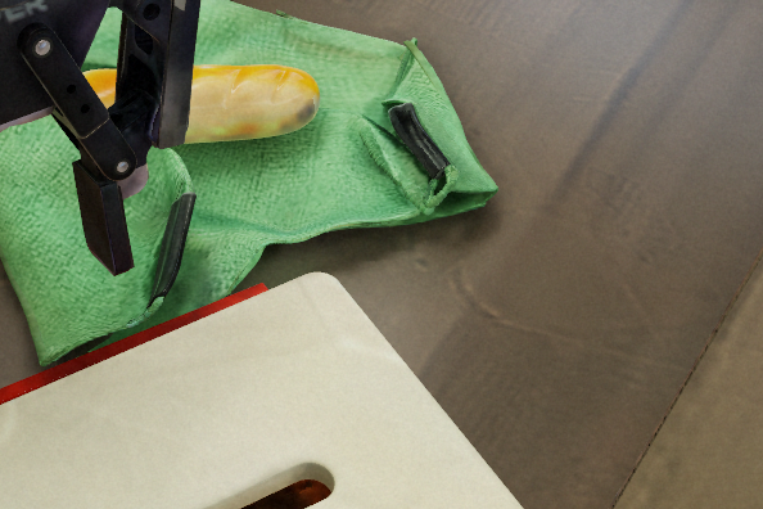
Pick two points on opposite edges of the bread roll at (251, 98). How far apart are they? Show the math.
True size ~ 3.0 cm
Endpoints: (251, 65), (251, 138)
Size in the image = 138 - 65 = 73 px
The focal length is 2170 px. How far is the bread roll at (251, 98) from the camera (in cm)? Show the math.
Depth = focal length * true size / size in the image = 2170 * 3.0 / 73 = 89.2 cm
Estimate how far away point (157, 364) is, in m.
0.690
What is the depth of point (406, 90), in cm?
92.7
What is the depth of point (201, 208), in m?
0.875
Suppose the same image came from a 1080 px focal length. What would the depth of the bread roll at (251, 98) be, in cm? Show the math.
Depth = focal length * true size / size in the image = 1080 * 3.0 / 73 = 44.4 cm
